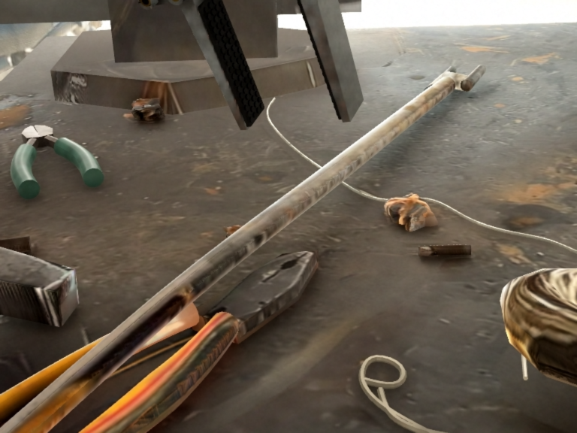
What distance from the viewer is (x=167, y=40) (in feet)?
2.373

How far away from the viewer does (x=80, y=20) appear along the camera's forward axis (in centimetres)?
73.0

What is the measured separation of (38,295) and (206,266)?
7.9cm

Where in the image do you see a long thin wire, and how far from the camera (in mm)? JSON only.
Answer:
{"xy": [448, 207], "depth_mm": 515}

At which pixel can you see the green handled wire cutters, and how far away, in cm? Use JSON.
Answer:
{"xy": [36, 140], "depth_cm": 61.8}

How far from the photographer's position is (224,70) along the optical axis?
464 mm

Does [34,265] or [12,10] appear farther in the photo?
[12,10]

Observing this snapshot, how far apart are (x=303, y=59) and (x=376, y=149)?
0.177 metres

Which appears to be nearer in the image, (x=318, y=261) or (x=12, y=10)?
(x=318, y=261)

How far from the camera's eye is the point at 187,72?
2.292 feet

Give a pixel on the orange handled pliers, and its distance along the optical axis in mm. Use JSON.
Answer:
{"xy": [254, 308], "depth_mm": 406}

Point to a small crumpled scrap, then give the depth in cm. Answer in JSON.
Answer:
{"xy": [143, 106], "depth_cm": 67.9}

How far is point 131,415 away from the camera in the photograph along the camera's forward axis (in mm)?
330

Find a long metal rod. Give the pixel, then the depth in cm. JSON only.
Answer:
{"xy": [115, 352], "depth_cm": 35.0}

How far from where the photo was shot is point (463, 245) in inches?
18.24

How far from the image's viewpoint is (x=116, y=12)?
0.713 meters

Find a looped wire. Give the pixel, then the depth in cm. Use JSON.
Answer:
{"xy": [390, 411], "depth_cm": 34.6}

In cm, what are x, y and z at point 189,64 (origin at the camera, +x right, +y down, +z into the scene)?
(-8.1, -12.4, 72.0)

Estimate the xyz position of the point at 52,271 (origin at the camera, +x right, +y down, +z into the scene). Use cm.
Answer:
(-11.3, 2.6, 42.1)

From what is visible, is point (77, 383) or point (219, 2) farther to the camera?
point (219, 2)

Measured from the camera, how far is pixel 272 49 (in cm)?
72.7

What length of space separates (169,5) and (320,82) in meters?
0.138

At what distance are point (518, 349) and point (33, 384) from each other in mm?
192
